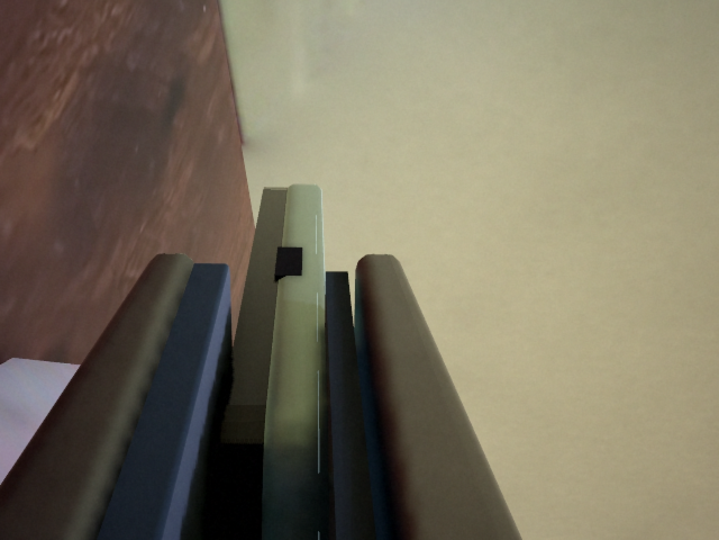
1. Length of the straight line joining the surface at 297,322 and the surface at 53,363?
7.5 in.
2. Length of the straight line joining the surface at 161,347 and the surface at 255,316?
0.8 in.
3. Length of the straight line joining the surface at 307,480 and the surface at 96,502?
0.8 in.
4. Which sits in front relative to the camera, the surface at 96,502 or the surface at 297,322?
The surface at 96,502.
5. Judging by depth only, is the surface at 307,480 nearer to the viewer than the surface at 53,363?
Yes.
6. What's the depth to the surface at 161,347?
2.4 in.
